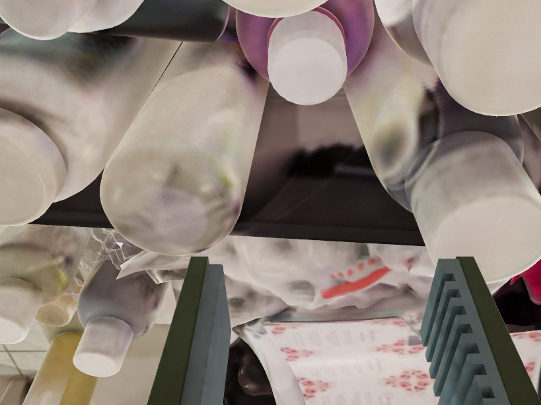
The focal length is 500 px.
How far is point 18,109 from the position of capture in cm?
15.9

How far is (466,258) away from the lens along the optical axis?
9.9 cm

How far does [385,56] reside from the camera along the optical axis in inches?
8.18

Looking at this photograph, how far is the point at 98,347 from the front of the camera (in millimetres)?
319

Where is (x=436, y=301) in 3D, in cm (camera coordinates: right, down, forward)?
(3.4, 2.0, 10.1)

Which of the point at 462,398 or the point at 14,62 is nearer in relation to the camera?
the point at 462,398

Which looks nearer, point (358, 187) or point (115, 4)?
point (115, 4)

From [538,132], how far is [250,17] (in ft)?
0.413

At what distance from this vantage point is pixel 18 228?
0.326 metres

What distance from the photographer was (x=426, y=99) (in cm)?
17.2

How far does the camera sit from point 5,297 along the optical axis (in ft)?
0.982

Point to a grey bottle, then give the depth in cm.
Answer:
(141, 301), 34.5 cm

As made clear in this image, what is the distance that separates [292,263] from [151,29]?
16.3 centimetres

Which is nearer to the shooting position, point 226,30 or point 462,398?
point 462,398

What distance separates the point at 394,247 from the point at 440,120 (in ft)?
0.404

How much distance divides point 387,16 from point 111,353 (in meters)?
0.265

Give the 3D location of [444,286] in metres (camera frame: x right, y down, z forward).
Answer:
(0.034, 0.016, 0.095)

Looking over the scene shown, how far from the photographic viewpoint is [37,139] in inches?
6.20
